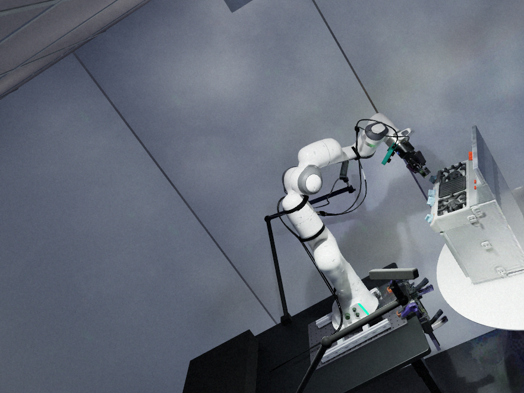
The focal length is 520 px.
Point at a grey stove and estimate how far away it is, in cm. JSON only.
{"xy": [486, 251], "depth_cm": 206.7}
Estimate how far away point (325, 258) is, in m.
2.070
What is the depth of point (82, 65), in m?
2.744
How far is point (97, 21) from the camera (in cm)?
203.8
